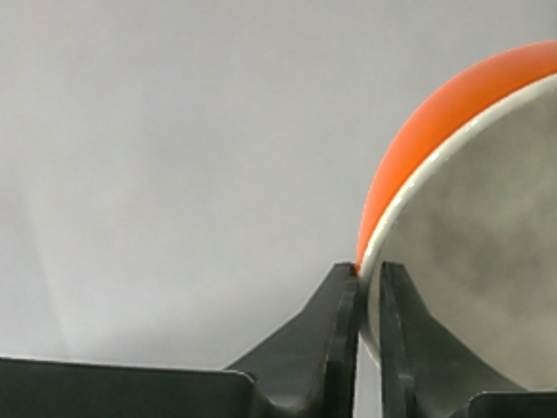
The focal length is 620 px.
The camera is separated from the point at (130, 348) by 48.5 centimetres.
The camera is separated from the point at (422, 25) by 31.6 centimetres.
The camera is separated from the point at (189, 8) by 31.0 centimetres.
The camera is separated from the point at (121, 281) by 43.6 centimetres.
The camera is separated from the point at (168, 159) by 37.0 centimetres.
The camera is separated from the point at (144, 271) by 43.0 centimetres.
